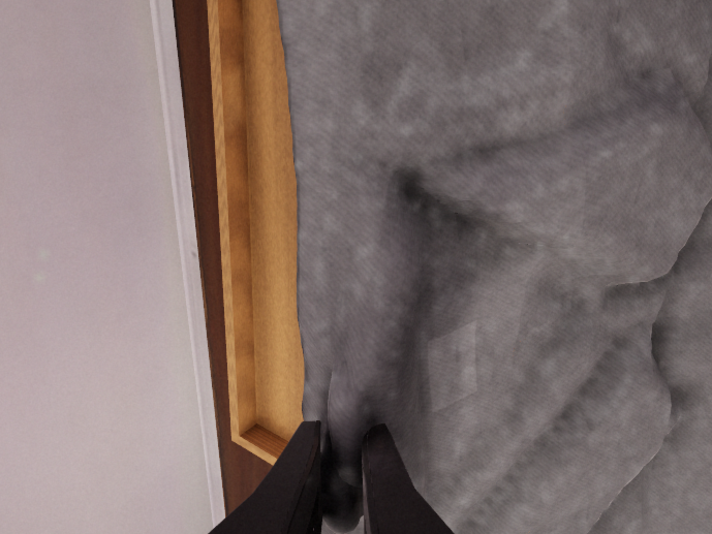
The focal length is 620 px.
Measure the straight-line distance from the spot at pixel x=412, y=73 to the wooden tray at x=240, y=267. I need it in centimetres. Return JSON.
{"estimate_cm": 28.1}

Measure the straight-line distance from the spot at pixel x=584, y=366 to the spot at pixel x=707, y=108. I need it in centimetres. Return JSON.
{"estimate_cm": 8.3}

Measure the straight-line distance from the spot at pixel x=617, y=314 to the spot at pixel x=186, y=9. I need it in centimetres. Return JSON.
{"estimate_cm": 30.4}

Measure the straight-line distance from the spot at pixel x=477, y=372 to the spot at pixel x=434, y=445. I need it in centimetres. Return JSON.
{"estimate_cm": 2.6}

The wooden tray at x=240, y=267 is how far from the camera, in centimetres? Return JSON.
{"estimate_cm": 38.8}

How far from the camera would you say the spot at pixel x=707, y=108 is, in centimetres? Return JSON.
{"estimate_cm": 17.4}

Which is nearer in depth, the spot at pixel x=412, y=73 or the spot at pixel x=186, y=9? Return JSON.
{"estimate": "spot at pixel x=412, y=73"}

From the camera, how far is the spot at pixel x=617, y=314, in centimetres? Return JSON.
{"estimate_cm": 19.2}

